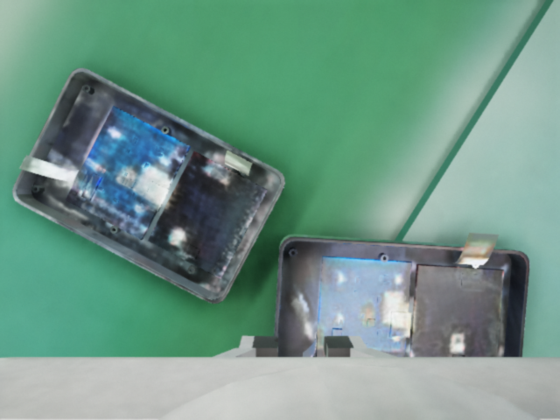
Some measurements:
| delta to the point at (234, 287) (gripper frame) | left by 0.033 metres; up by 0.014 metres; forward by 0.062 metres |
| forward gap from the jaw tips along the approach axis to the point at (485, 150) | 0.050 metres |
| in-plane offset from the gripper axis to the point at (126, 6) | left by 0.091 metres; up by 0.167 metres |
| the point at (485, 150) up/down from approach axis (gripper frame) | up by 0.089 metres |
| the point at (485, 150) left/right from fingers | right by 0.098 metres |
